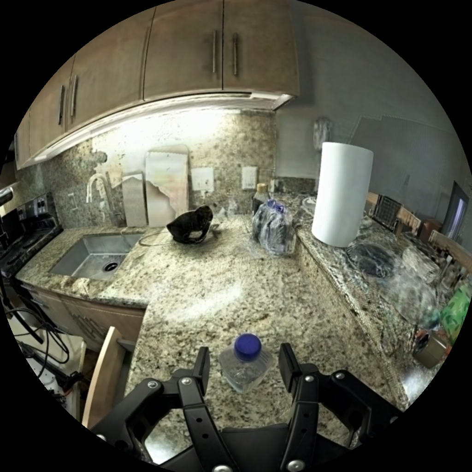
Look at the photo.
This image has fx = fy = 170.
Query: What's the hand-relative offset to the paper towel roll at pixel <340, 170>? No need to be exact.
Result: Right 10 inches; up 10 inches; forward 9 inches.
Query: how much to move the arm left or right and up or down so it lines up with the empty water bottle at pixel <238, 380>
No need to be exact.
Result: Left 0 inches; down 3 inches.
Query: how much left or right till im lined up with the translucent packaging at pixel <400, 276>
No need to be exact.
Result: Right 14 inches.
